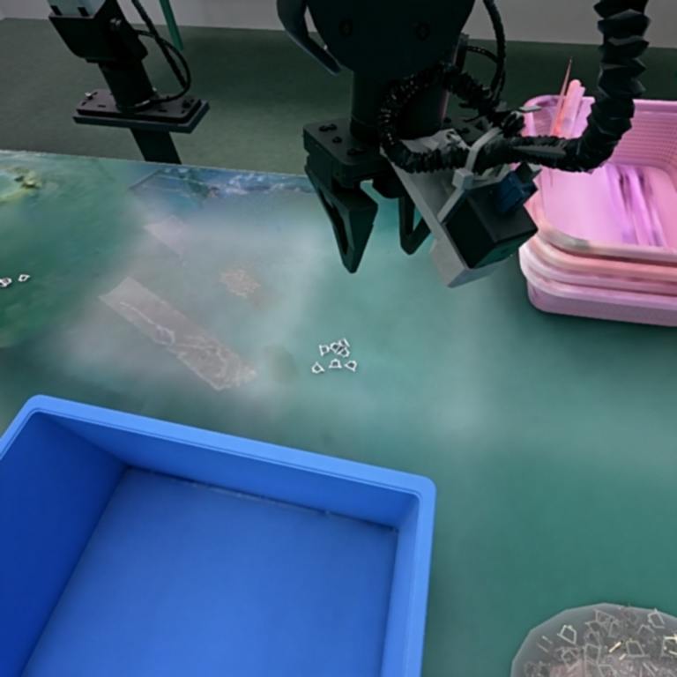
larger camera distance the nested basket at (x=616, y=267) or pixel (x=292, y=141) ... pixel (x=292, y=141)
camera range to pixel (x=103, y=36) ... 528mm
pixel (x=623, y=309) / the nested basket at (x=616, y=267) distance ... 76mm
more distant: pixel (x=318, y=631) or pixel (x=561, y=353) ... pixel (x=561, y=353)
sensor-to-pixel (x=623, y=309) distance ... 384mm
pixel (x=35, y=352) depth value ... 418mm
